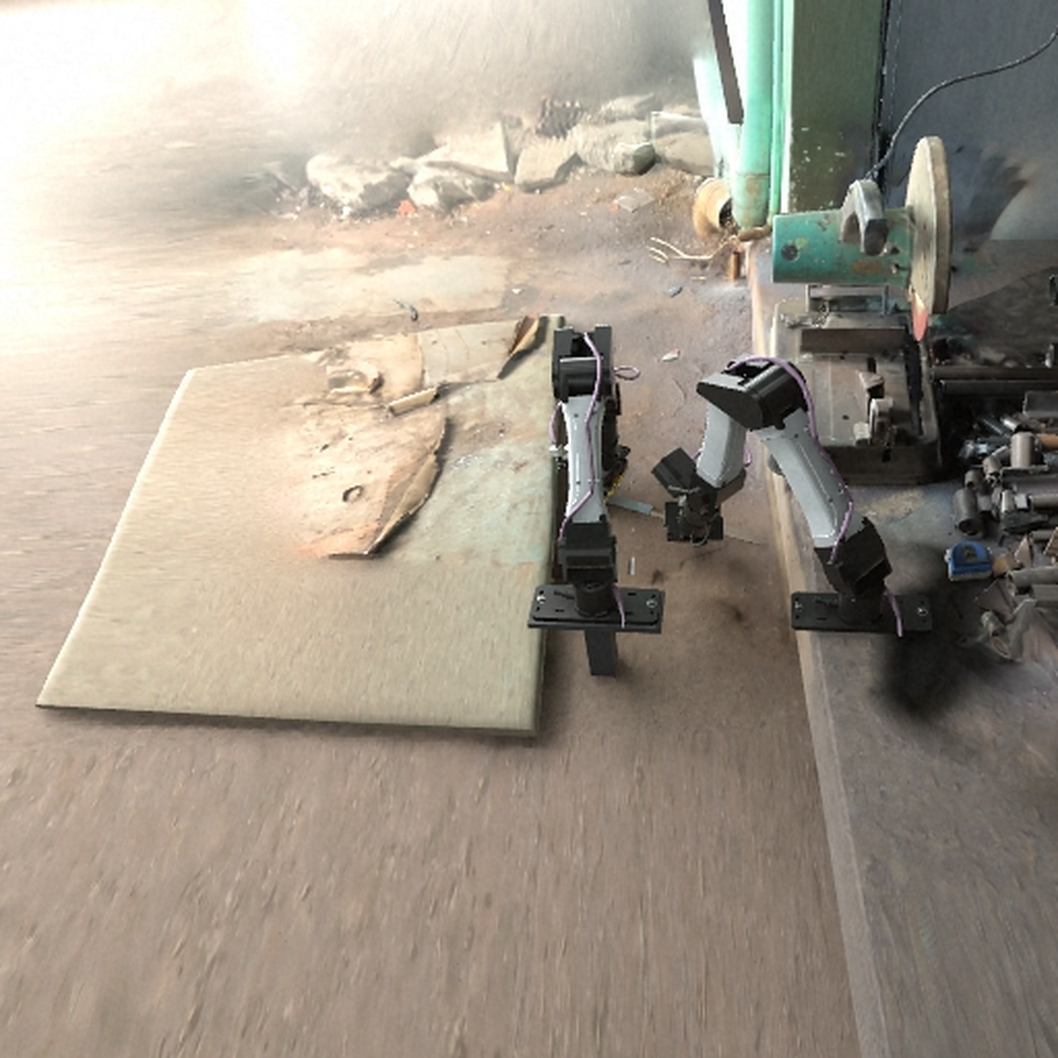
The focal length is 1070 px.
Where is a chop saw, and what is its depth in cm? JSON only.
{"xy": [823, 240], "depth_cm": 174.0}
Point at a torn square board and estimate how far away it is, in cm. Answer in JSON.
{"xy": [362, 558], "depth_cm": 200.3}
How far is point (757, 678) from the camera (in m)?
1.730
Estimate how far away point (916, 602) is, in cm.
159.4
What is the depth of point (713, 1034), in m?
1.333
